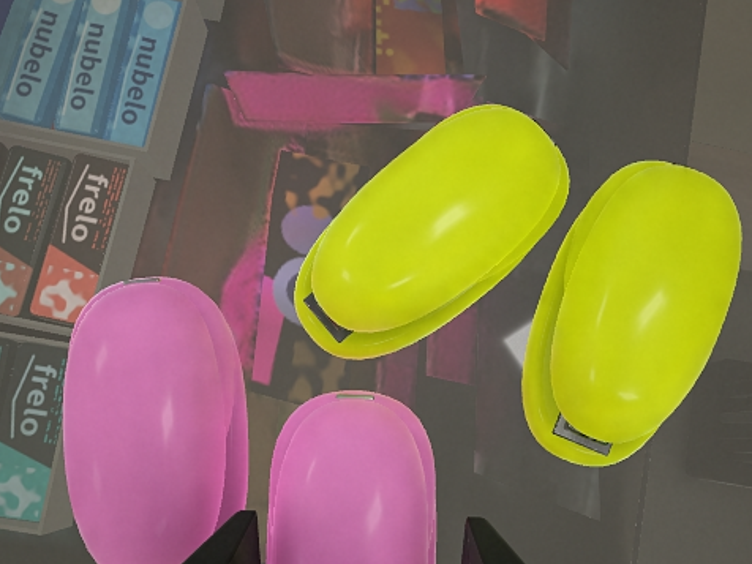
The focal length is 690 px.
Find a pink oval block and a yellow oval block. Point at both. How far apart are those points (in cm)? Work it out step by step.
Pink oval block: pixel (343, 533), depth ≈ 11.0 cm
Yellow oval block: pixel (454, 247), depth ≈ 11.7 cm
Gap in the image plane ≈ 5.0 cm
Depth gap = 11.7 - 11.0 = 0.7 cm
Total distance = sqrt(gap in the image plane^2 + depth gap^2) = sqrt(5.0^2 + 0.7^2) = 5.0 cm
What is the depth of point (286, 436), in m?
0.123
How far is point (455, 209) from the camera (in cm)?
11.8
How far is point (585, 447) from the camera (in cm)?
12.8
